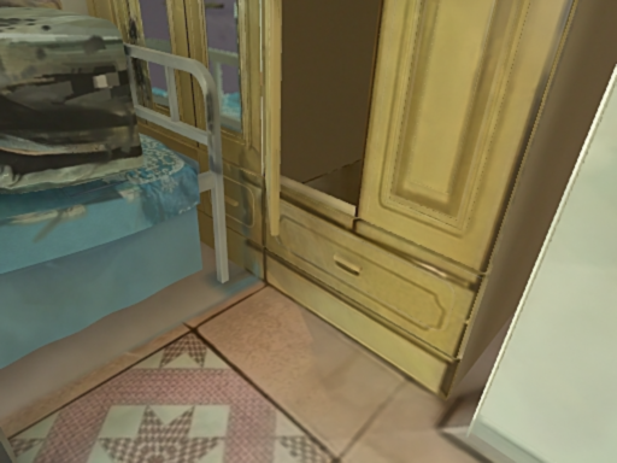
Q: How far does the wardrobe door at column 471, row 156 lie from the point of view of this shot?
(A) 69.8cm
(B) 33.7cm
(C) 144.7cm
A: A
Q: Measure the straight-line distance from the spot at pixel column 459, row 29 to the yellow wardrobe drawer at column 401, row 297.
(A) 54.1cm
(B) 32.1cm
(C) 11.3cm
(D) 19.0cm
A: A
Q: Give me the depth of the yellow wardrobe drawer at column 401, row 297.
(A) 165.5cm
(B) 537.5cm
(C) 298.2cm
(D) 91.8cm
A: D
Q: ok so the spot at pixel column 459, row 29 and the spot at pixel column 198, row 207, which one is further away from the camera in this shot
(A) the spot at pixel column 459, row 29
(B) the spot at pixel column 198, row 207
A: B
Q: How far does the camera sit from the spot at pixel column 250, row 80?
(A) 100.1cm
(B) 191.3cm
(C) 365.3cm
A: A
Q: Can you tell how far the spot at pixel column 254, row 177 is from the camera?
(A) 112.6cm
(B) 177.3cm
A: A
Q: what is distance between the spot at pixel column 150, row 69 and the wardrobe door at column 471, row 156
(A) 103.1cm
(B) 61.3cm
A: A
